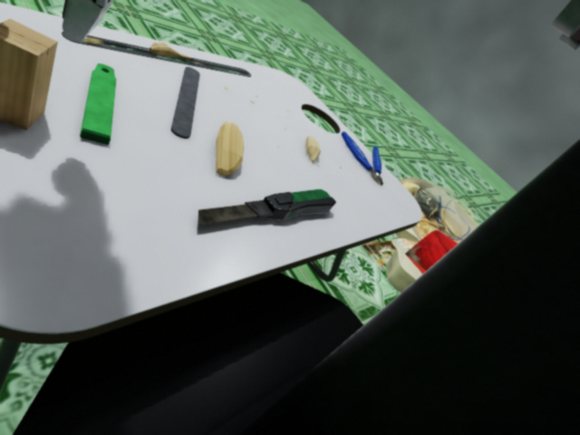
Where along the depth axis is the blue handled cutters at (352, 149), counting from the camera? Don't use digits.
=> Nine hundred six millimetres.
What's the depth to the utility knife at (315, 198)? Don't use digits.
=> Six hundred thirty millimetres.
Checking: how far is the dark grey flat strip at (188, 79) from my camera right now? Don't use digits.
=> Seven hundred thirty millimetres.
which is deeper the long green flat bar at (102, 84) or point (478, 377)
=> The long green flat bar at (102, 84).
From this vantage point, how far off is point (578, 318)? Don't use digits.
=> One hundred eighty-eight millimetres.
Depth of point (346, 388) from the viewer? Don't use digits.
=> Two hundred eighty-seven millimetres.
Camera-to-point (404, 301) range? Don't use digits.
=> Two hundred fifty-one millimetres.
